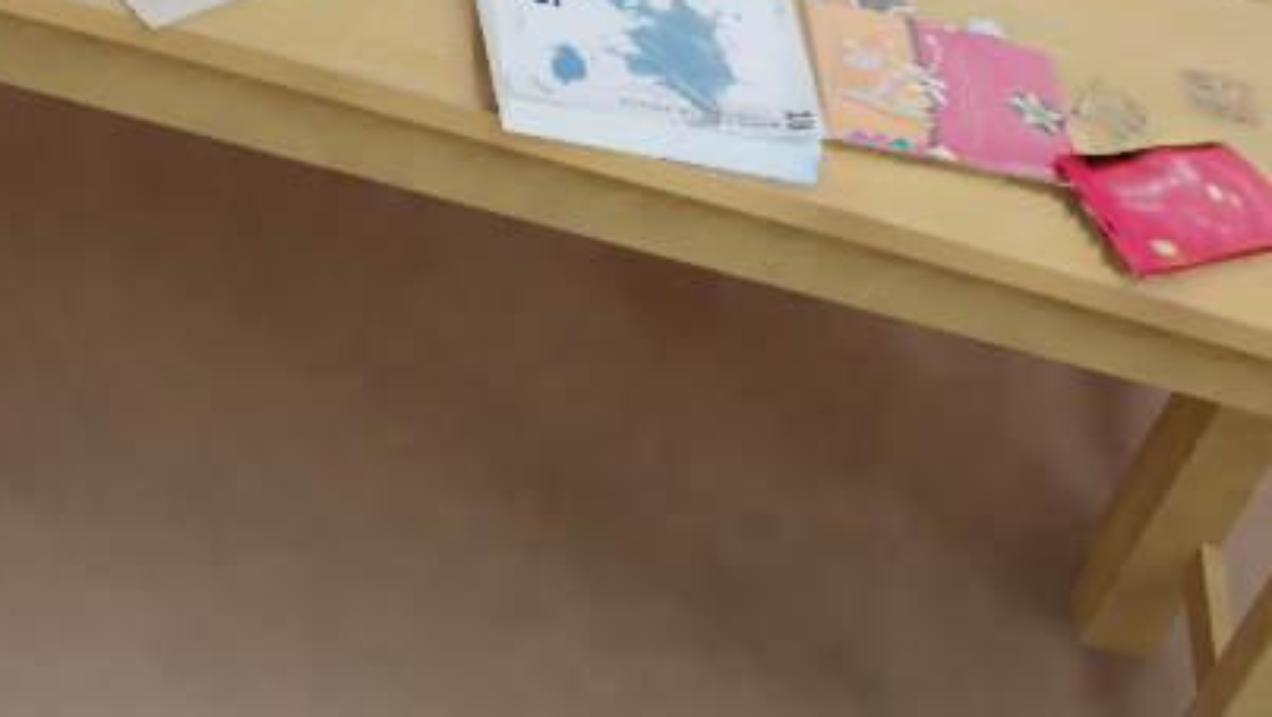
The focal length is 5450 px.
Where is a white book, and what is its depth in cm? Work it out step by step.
Location: (601, 39)
Edges: (483, 29), (813, 89)
Apparent size = √((813 − 483)² + (89 − 29)²) = 335 px
Physical size ≈ 28.4 cm
Distance = focal length × physical size ÷ apparent size = 5450 × 28.4 ÷ 335 = 462.0 cm
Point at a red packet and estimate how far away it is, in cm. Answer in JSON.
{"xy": [1166, 184], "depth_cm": 462.0}
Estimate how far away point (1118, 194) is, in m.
4.581
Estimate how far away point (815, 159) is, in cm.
446.1
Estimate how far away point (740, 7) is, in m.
4.565
